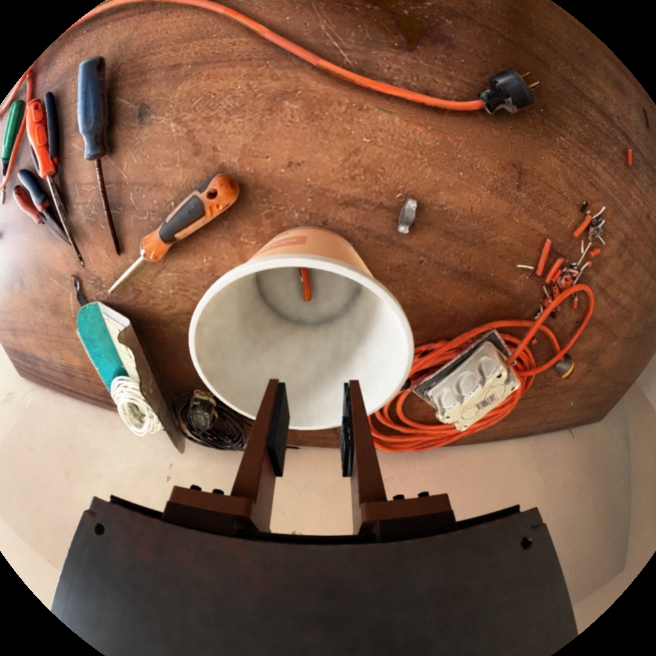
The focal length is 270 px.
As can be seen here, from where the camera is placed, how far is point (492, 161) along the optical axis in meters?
0.181

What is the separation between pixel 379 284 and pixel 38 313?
1.705ft

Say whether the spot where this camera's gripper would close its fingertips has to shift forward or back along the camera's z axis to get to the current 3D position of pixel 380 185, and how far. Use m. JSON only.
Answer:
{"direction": "forward", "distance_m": 0.075}

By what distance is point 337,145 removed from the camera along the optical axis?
0.600 ft

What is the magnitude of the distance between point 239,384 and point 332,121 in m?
0.216

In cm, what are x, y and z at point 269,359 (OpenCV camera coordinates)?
(-5.1, 2.7, 23.2)

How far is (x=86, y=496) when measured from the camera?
10.75 inches

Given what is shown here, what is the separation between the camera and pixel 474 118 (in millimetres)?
160

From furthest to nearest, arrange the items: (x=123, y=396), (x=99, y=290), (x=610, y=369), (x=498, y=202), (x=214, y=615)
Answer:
(x=610, y=369)
(x=123, y=396)
(x=99, y=290)
(x=498, y=202)
(x=214, y=615)

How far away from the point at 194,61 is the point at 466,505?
0.689m

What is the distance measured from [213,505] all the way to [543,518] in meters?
0.635

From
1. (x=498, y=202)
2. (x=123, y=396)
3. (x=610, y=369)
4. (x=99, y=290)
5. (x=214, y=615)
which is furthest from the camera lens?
(x=610, y=369)

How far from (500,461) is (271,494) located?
55.4 centimetres

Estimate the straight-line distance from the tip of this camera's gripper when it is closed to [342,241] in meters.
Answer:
0.128

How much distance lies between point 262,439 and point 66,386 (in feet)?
1.970

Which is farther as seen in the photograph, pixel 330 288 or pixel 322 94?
pixel 330 288

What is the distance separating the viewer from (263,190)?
0.671 ft

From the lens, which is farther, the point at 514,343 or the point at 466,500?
the point at 466,500

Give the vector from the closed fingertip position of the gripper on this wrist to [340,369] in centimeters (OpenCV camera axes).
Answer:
(1.7, 0.0, 10.0)

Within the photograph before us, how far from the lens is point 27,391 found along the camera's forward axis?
0.364 m

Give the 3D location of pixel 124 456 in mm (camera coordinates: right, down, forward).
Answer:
(-362, 228, 354)

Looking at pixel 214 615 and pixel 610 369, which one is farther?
pixel 610 369

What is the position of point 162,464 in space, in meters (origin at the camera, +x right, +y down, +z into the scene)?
(-0.282, 0.233, 0.365)

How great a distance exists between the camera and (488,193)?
20.0 cm

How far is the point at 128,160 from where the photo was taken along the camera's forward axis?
0.172m

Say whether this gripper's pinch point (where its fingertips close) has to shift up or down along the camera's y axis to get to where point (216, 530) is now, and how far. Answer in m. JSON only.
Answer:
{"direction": "down", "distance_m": 0.021}

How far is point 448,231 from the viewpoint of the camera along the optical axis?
0.739 ft
